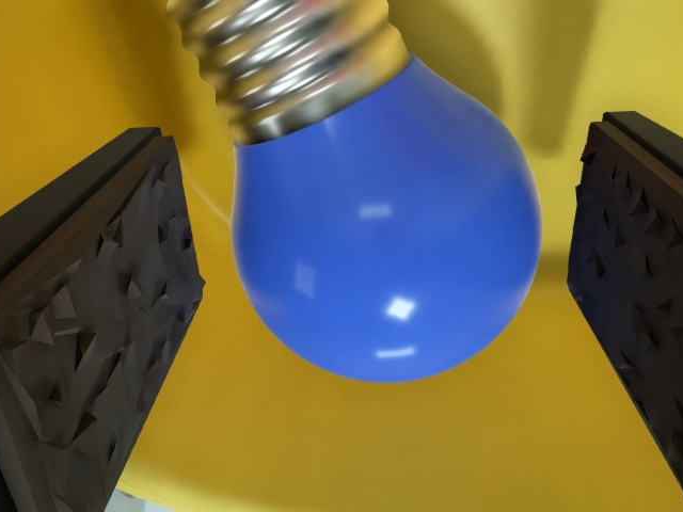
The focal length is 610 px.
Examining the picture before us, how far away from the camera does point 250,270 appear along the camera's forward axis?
76 mm

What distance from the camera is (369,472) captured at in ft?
0.329

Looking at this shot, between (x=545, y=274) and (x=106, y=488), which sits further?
(x=545, y=274)

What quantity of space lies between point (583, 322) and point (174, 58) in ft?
0.284

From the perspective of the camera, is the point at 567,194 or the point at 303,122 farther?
the point at 567,194

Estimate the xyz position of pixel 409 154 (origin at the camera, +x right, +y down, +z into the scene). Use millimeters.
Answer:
(8, -11, 67)

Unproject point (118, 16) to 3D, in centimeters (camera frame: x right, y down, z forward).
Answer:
(-3.2, -3.5, 9.0)

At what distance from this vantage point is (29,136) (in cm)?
7.6

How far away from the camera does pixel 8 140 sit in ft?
0.237

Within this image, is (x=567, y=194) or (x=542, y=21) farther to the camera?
(x=567, y=194)

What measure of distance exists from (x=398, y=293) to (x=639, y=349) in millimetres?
26

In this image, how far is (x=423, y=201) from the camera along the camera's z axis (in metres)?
0.066

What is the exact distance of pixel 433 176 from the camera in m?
0.066

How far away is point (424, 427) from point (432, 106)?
59mm

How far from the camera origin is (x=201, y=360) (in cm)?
10.3

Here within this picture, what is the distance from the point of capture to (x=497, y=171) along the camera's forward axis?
2.76 inches

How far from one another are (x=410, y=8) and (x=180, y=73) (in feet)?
0.122

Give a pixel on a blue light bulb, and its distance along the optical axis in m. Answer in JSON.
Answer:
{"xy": [403, 269], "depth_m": 0.066}
